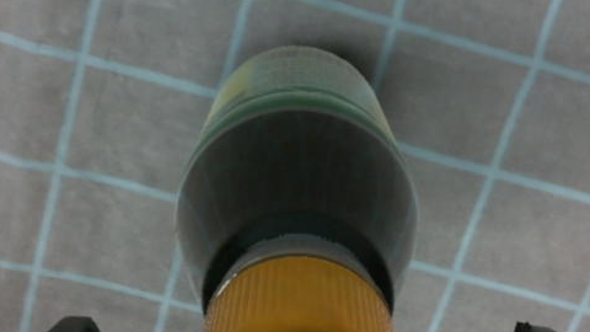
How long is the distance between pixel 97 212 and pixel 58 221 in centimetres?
1.4

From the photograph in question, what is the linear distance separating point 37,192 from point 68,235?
0.019 m

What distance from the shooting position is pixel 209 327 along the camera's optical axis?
11.7cm

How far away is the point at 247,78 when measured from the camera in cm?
20.9

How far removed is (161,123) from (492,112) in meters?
0.110

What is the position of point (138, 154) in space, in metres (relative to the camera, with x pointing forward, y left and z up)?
(0.260, 0.054, 0.004)

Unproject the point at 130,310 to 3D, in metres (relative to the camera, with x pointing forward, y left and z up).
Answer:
(0.279, 0.060, -0.052)

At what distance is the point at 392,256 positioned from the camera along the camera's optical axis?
143mm

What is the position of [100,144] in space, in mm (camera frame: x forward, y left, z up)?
(258, 67, 7)

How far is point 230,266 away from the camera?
134mm

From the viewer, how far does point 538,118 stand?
25.4cm

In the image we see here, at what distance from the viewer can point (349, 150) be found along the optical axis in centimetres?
15.5

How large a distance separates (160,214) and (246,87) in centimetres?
8.6

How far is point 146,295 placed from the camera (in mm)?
277

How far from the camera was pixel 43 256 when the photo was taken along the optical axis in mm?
269

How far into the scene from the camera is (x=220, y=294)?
123 millimetres
